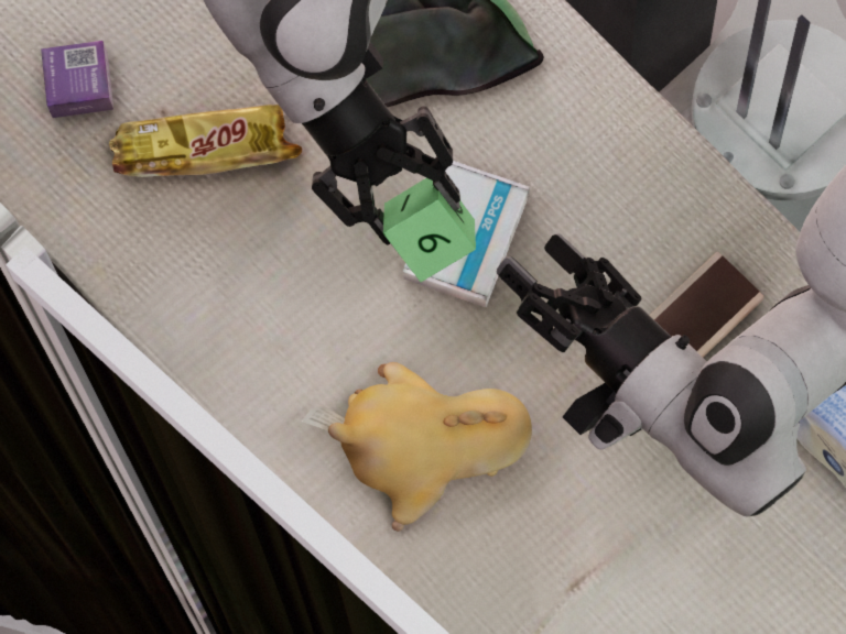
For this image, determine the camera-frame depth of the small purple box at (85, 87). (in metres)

3.05 m

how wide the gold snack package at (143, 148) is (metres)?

0.06 m

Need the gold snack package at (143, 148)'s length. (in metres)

0.18 m

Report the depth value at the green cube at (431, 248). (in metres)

2.82 m

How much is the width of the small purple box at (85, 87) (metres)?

0.07 m

